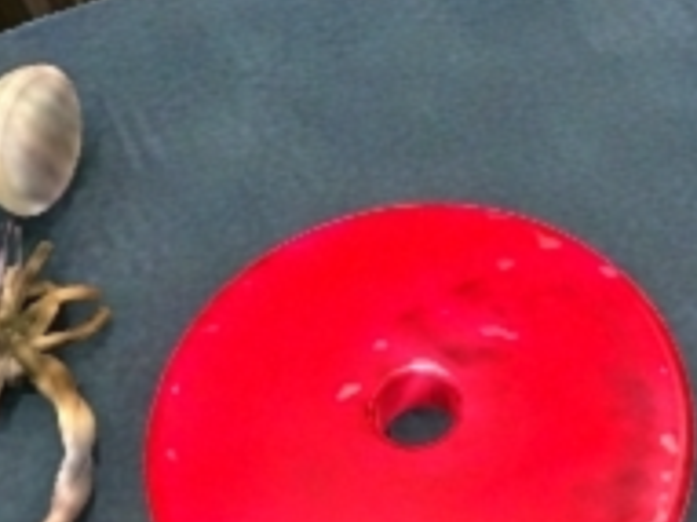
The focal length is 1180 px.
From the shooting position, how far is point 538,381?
20.5 centimetres

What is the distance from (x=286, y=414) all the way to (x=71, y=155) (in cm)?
8.8

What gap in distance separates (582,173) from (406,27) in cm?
6.4

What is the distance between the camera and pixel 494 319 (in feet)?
0.705

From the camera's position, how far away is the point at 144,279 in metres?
0.250

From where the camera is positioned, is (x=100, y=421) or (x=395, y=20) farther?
(x=395, y=20)

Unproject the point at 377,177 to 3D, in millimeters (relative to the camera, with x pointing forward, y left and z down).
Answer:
(259, -7, -18)

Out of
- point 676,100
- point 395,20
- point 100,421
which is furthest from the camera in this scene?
point 395,20

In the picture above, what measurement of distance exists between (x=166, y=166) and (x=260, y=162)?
0.071 ft

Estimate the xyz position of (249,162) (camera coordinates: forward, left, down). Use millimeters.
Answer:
(267, 22, -22)

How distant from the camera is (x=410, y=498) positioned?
0.641ft

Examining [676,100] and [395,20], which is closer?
[676,100]

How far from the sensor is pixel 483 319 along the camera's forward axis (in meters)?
0.215

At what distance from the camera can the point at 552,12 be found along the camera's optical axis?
284 millimetres

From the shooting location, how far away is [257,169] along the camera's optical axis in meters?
0.265

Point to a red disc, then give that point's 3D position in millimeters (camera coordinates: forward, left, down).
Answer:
(578,407), at (201, -39, 25)

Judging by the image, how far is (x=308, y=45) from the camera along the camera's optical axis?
0.289m
